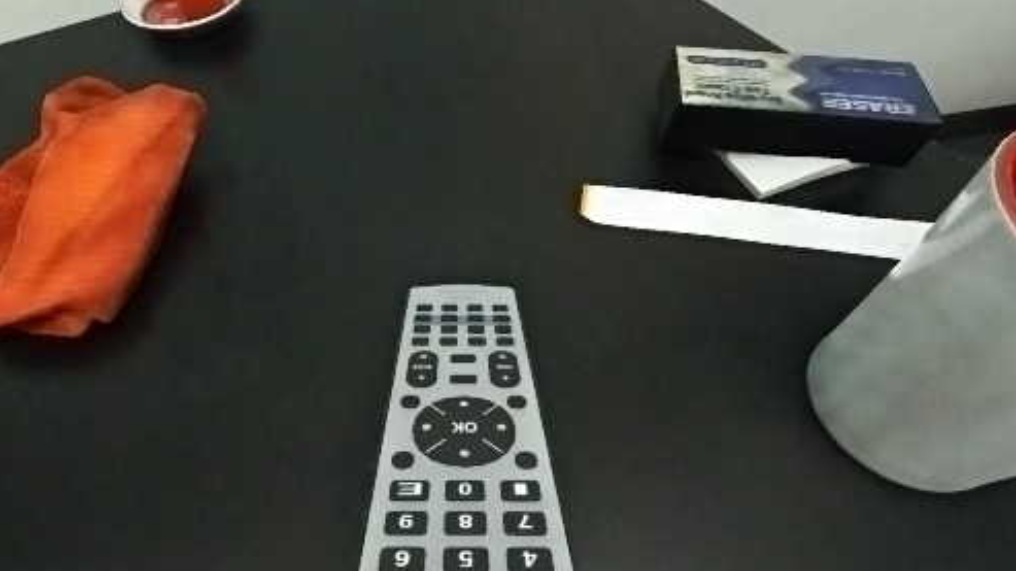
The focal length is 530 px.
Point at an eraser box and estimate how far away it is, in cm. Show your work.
Location: (757, 99)
Edges: (797, 156), (805, 55)
Size in the image = √((805 - 797)² + (156 - 55)²) = 101 px
Real size ≈ 5.6 cm
Depth = focal length · real size / size in the image = 530 · 5.6 / 101 = 29.4 cm
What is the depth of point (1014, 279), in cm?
13.3
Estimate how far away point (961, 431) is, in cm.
16.6
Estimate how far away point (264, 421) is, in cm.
22.3
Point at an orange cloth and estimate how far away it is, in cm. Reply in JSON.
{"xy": [97, 186], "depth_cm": 25.4}
